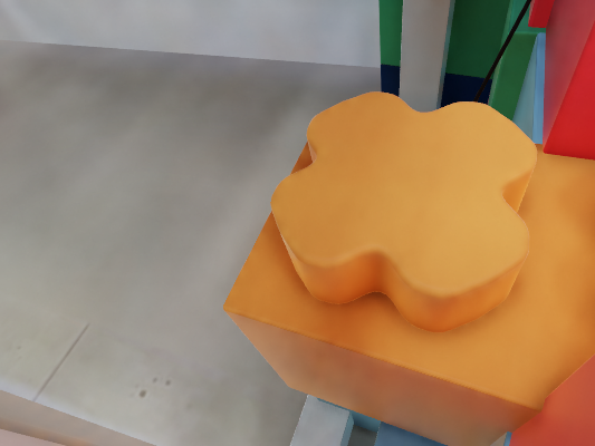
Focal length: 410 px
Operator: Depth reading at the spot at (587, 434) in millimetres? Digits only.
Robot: 101
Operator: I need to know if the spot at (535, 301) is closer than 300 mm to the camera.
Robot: Yes.
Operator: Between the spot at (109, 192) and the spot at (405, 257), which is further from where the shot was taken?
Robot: spot at (109, 192)
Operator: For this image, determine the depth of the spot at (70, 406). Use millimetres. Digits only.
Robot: 512
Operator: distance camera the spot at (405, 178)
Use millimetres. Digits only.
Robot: 181
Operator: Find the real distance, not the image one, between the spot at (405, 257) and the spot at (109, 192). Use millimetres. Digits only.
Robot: 699
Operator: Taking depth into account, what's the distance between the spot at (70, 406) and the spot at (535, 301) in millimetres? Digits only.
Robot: 542
